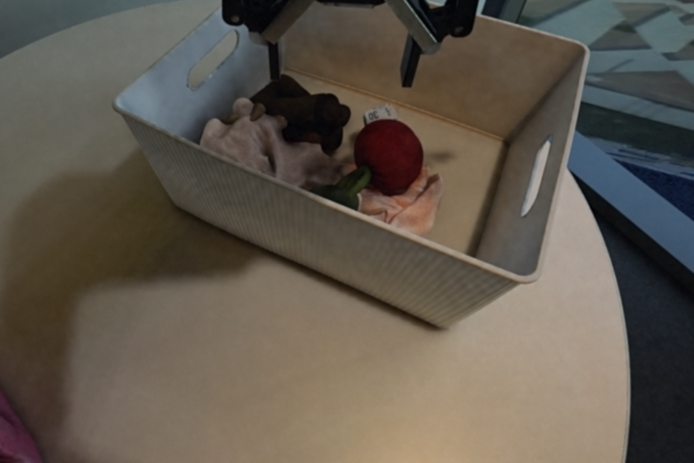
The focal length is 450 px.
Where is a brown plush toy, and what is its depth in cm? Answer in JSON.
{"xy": [323, 112], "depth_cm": 50.0}
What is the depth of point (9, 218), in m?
0.520
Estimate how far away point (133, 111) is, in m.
0.430
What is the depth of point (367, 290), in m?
0.453
